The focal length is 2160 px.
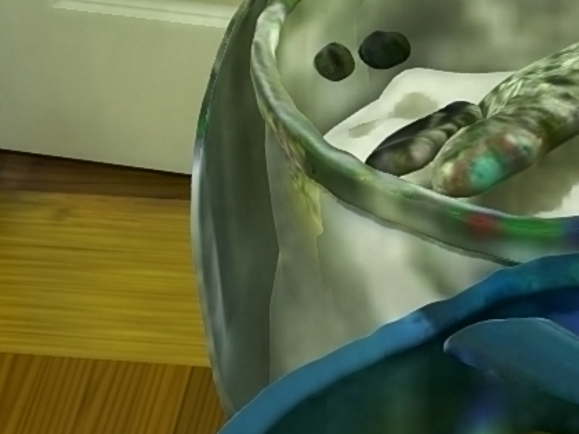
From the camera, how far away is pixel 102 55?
237.8 centimetres

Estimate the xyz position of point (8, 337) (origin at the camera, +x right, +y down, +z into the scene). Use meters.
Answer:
(-0.295, 0.127, 2.279)

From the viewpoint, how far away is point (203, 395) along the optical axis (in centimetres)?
219.4

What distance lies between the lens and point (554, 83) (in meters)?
1.812

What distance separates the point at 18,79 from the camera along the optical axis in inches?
95.85

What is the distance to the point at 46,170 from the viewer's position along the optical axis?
2493mm

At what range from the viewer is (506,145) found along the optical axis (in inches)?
69.29

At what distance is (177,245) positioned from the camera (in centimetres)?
237.8

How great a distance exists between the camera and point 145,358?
2242 millimetres

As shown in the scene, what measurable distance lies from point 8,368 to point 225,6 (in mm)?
444

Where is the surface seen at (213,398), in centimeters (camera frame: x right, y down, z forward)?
(-7.7, 18.4, 219.0)

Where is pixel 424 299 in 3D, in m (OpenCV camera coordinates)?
(0.110, 0.067, 1.751)

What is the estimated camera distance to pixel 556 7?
6.710ft

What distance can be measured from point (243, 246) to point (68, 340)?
1.191ft
